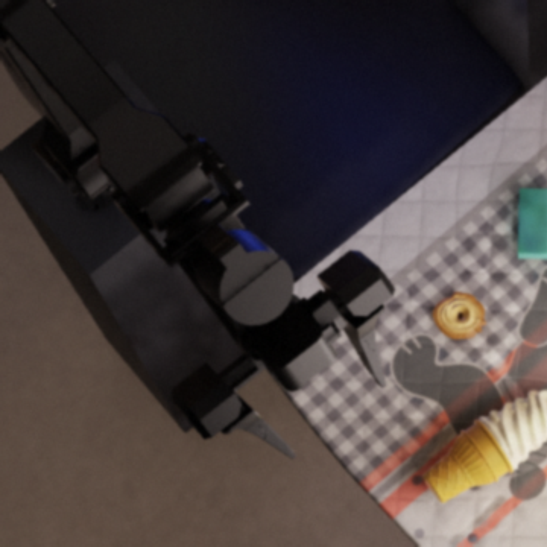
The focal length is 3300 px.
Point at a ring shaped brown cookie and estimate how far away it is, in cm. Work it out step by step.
Pixel: (447, 312)
Endpoints: (440, 329), (481, 302)
Size in the image = √((481 - 440)² + (329 - 302)²) = 49 px
Actual size ≈ 4.3 cm
Distance = focal length · actual size / size in the image = 3300 · 4.3 / 49 = 289.6 cm
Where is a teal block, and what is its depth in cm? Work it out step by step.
Pixel: (531, 211)
Endpoints: (534, 188), (534, 257)
Size in the image = 257 - 188 = 69 px
Actual size ≈ 6.2 cm
Distance = focal length · actual size / size in the image = 3300 · 6.2 / 69 = 296.5 cm
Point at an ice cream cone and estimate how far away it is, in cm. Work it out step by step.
Pixel: (502, 436)
Endpoints: (483, 416), (517, 467)
Size in the image = √((517 - 483)² + (467 - 416)²) = 61 px
Actual size ≈ 5.3 cm
Distance = focal length · actual size / size in the image = 3300 · 5.3 / 61 = 286.7 cm
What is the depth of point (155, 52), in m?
3.477
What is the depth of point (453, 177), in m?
2.902
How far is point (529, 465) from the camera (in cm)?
284.0
